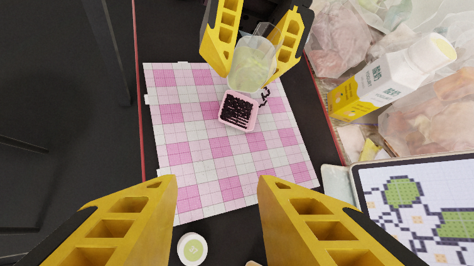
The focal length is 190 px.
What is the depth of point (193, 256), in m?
0.181
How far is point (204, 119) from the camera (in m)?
0.247
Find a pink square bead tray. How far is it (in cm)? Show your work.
Position in the image: (250, 123)
Edge pixels: (221, 104), (256, 117)
Apparent size = √((256 - 221)² + (117 - 104)²) = 37 px
Physical size ≈ 5.1 cm
Depth = focal length · physical size / apparent size = 190 · 5.1 / 37 = 26.2 cm
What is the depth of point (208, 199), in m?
0.216
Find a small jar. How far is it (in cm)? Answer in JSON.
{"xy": [248, 74], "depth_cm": 15.3}
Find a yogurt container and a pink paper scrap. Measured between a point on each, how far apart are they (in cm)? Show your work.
Yogurt container: at (346, 105), depth ≈ 29.1 cm
Pink paper scrap: at (348, 138), depth ≈ 31.6 cm
Offset across the image ≈ 5.4 cm
Depth offset = 31.6 - 29.1 = 2.5 cm
Straight-line distance = √(offset across the image² + depth offset²) = √(5.4² + 2.5²) = 6.0 cm
